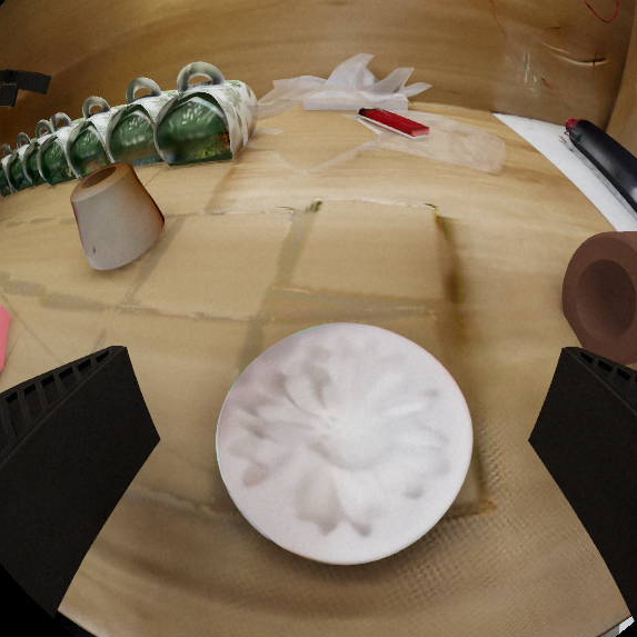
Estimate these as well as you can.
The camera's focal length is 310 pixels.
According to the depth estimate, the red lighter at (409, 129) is 21 centimetres from the camera.
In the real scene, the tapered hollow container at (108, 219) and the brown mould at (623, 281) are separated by 23 centimetres, point to point.
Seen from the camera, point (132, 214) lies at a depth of 13 centimetres.
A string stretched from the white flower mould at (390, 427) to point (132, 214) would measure 15 centimetres.
